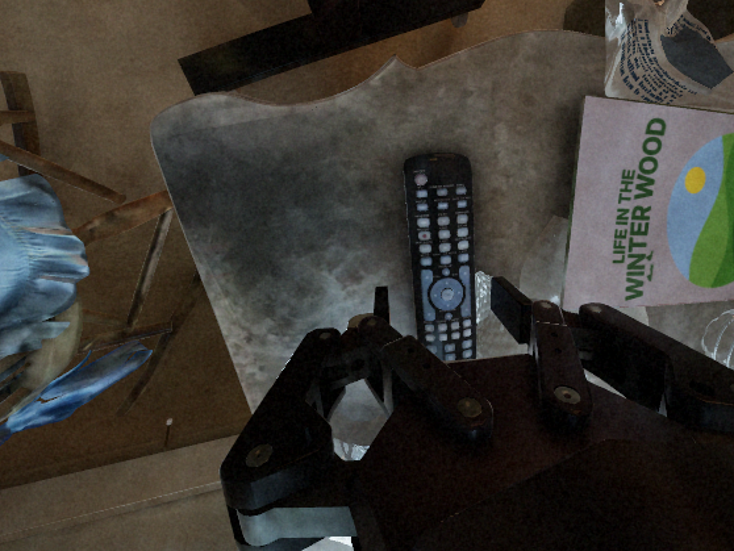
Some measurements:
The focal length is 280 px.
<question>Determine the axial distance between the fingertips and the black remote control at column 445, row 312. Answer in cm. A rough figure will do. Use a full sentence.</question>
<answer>Along the tool axis, the black remote control at column 445, row 312 sits beyond the tool tip by 3 cm.</answer>
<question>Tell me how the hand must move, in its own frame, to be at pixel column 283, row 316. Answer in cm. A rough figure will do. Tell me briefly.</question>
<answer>Move 11 cm left, 4 cm down and 6 cm forward.</answer>
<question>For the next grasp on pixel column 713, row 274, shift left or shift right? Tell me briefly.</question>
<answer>Pixel column 713, row 274 lies to the gripper's right.</answer>
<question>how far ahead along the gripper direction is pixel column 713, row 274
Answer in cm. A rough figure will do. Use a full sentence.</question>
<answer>The forward offset of pixel column 713, row 274 from the gripper's fingertips along the gripper's pointing direction is 4 cm.</answer>
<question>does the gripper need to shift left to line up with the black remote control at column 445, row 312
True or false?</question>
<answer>false</answer>
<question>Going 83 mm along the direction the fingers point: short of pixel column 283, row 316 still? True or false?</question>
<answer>false</answer>
